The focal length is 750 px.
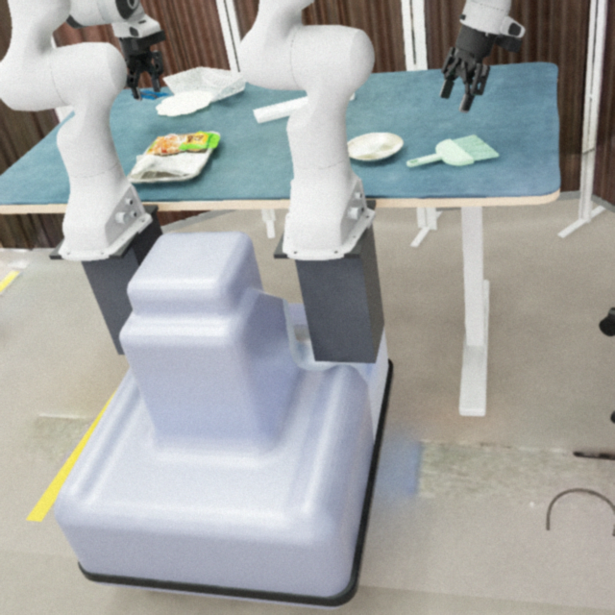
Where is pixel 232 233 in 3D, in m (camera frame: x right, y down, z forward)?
(-0.151, -0.149, 1.506)

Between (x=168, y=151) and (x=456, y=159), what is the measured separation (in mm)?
728

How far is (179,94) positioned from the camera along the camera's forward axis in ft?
7.356

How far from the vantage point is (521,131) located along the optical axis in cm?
173.0

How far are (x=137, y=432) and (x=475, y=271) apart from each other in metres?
0.997

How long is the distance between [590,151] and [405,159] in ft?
3.658

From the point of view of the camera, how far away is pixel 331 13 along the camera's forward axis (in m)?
2.456

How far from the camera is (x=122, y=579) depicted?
1.598 m

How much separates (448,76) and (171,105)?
92.1 centimetres

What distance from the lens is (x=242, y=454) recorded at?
60.48 inches

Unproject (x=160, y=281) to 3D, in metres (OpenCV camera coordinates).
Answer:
(-0.274, -0.049, 1.408)

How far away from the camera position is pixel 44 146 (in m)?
2.111

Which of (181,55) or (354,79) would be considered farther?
(181,55)

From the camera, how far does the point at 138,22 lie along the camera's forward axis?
188.5 centimetres

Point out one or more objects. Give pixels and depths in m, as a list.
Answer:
- white scalloped mat [194, 102]: 2.192 m
- light green hand brush [467, 152]: 1.667 m
- white printed package [176, 163]: 1.790 m
- white wire mesh stand [215, 74]: 2.237 m

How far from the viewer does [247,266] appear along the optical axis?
1485mm

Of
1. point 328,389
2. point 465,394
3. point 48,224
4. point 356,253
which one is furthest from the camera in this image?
point 48,224

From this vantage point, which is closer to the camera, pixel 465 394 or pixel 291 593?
pixel 291 593
